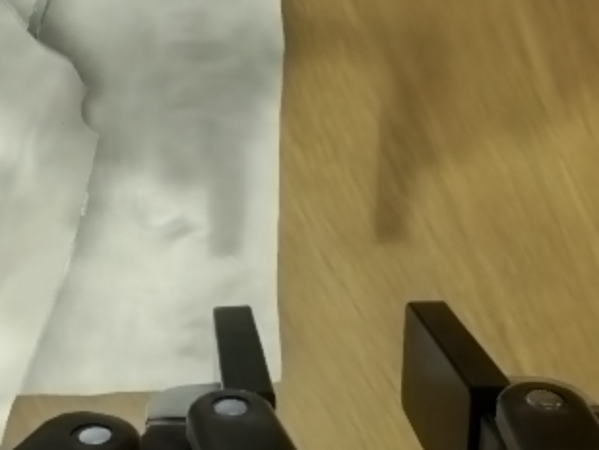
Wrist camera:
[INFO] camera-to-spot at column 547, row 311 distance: 21.7 cm
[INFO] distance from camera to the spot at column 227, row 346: 14.9 cm
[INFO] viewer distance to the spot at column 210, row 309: 20.2 cm
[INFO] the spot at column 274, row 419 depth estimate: 11.9 cm
